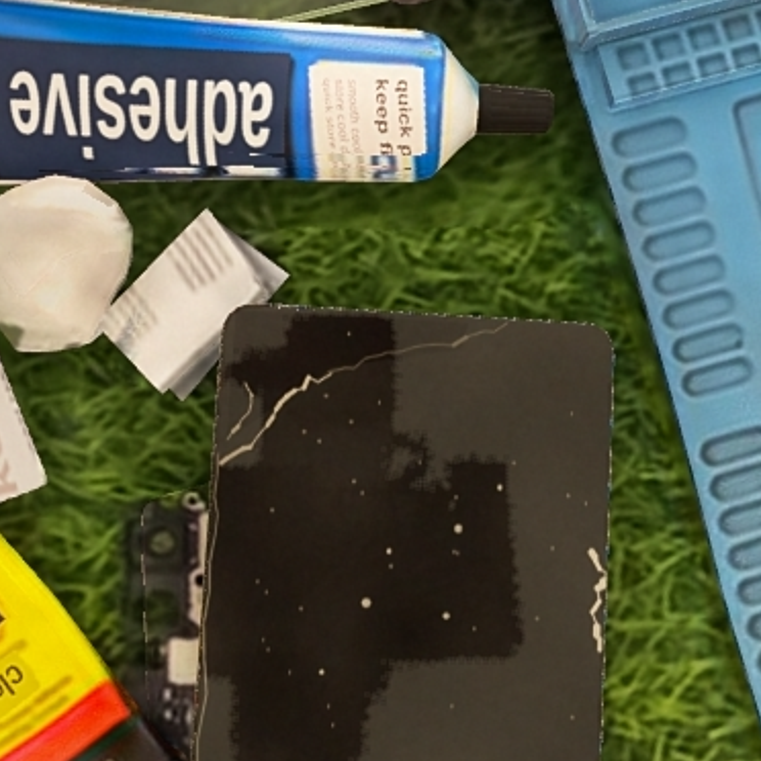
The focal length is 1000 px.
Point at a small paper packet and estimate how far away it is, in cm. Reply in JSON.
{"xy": [197, 297], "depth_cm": 19.8}
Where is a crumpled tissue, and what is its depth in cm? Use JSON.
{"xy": [35, 246], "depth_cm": 18.8}
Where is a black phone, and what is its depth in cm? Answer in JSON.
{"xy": [373, 536], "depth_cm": 18.4}
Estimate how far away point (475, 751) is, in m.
0.18
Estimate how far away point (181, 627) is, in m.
0.19
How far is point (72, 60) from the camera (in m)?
0.19
